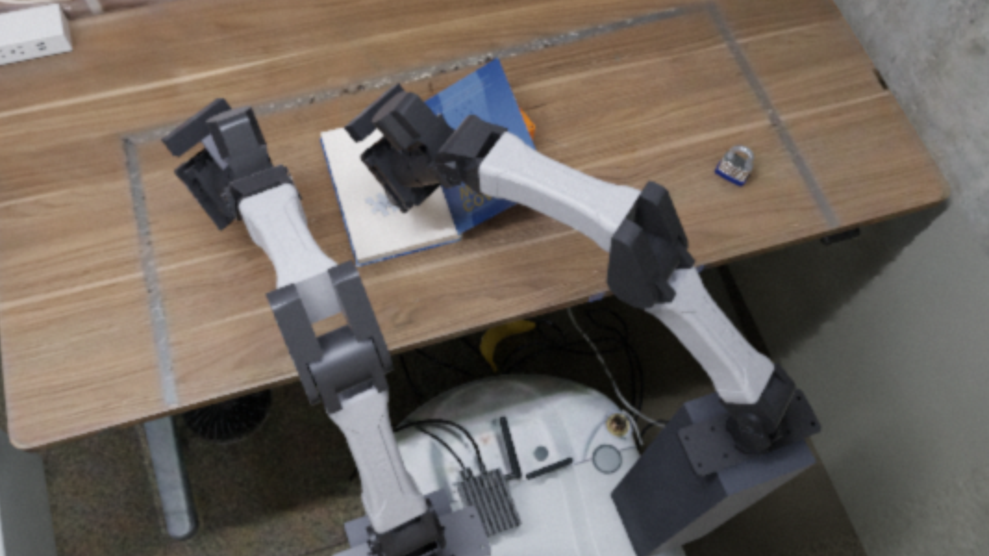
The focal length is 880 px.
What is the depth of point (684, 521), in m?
1.40
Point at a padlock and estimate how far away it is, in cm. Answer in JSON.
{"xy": [734, 173], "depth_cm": 139.5}
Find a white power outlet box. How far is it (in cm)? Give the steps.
Position in the image: (45, 32)
Edges: (16, 11), (25, 60)
Size in pixels = sqrt((25 - 16)^2 + (60 - 11)^2) = 50 px
True size: about 8.0 cm
Distance from the camera = focal length * true size / size in pixels = 880 * 8.0 / 50 = 140.8 cm
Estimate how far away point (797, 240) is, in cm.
138.3
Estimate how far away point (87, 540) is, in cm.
194.1
